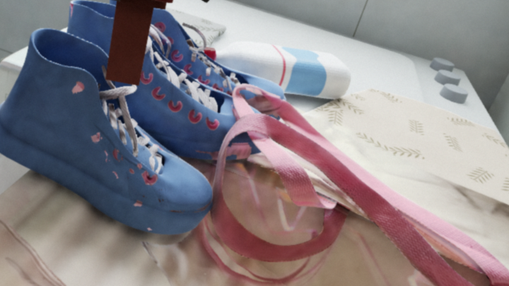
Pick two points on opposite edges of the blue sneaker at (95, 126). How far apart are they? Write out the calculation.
Actual size ≈ 20.1 cm
Endpoints: (16, 80), (212, 194)
Apparent size = sqrt((212 - 16)^2 + (194 - 80)^2) = 227 px
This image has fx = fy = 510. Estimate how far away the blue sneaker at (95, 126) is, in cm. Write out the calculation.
Depth = focal length * actual size / apparent size = 510 * 20.1 / 227 = 45.2 cm
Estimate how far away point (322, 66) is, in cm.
71.3
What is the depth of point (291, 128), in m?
0.512
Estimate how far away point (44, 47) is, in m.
0.418
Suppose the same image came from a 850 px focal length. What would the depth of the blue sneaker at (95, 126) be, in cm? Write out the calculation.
Depth = focal length * actual size / apparent size = 850 * 20.1 / 227 = 75.3 cm
